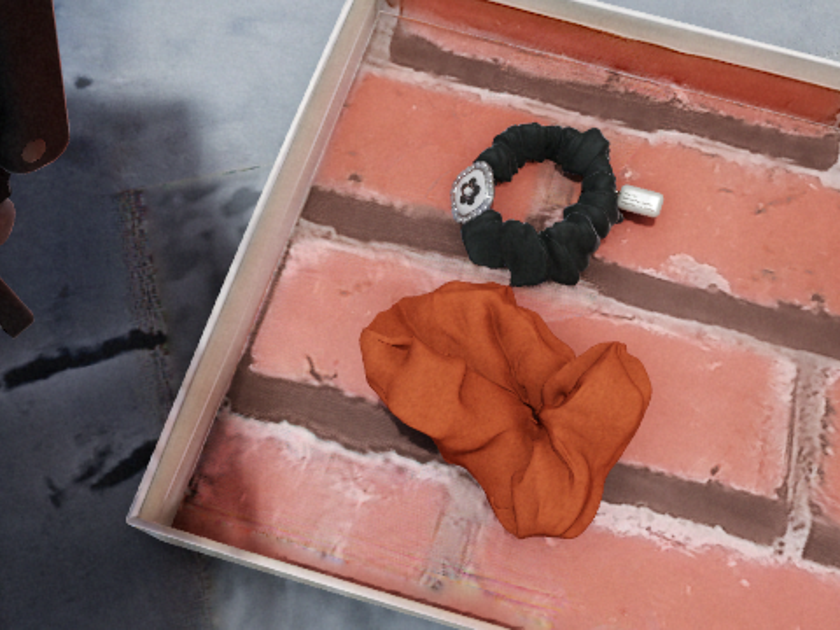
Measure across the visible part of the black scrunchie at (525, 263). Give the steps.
Actual size ≈ 6.9 cm
Edge pixels: (484, 265), (610, 142)
Size in the image = √((610 − 484)² + (265 − 142)²) = 176 px
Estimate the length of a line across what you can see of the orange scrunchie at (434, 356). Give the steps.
Actual size ≈ 8.3 cm
Edge pixels: (427, 294), (605, 477)
Size in the image = √((605 − 427)² + (477 − 294)²) = 255 px
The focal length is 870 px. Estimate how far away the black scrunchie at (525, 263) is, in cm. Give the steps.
Depth = focal length × actual size ÷ size in the image = 870 × 6.9 ÷ 176 = 34.1 cm
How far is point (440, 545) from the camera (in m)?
0.291
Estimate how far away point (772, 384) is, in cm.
32.3
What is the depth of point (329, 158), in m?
0.346
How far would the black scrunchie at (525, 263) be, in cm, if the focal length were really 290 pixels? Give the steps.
Depth = focal length × actual size ÷ size in the image = 290 × 6.9 ÷ 176 = 11.4 cm
